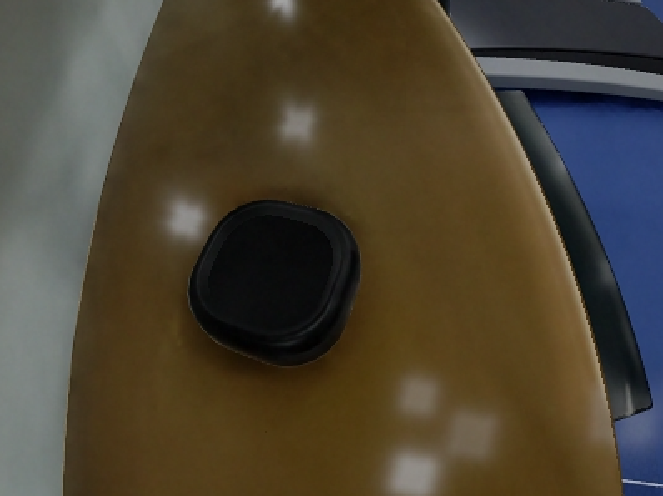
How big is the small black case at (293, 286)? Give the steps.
Physical size ≈ 5.4 cm
Edge pixels: (201, 252), (352, 309)
Size in pixels = sqrt((352 - 201)^2 + (309 - 252)^2) = 161 px
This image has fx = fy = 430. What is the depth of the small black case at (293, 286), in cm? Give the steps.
Depth = focal length * physical size / size in pixels = 430 * 5.4 / 161 = 14.4 cm
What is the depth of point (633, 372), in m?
0.21
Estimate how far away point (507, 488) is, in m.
0.11
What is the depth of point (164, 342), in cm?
15.7
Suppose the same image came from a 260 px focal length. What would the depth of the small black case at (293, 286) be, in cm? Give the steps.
Depth = focal length * physical size / size in pixels = 260 * 5.4 / 161 = 8.7 cm
